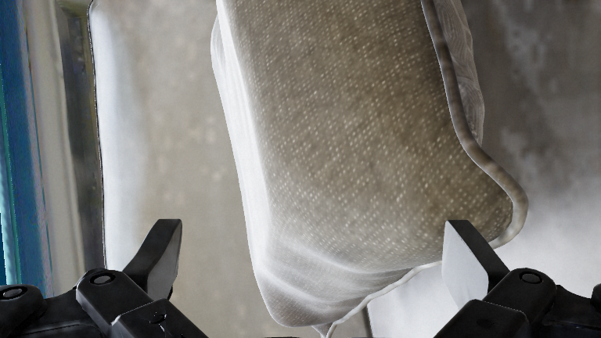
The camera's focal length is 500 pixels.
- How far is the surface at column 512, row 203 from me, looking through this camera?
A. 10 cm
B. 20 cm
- B. 20 cm
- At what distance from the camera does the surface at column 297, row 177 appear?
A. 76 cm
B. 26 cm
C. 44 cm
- B. 26 cm
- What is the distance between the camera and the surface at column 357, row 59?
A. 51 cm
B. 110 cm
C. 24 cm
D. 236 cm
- C. 24 cm
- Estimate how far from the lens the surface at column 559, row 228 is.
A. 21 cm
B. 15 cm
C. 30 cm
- C. 30 cm
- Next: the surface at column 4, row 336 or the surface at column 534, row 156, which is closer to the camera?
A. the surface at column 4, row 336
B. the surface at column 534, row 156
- A. the surface at column 4, row 336
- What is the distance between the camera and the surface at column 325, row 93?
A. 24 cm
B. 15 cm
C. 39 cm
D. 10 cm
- A. 24 cm
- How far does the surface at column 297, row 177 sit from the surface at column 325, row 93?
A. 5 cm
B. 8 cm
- A. 5 cm
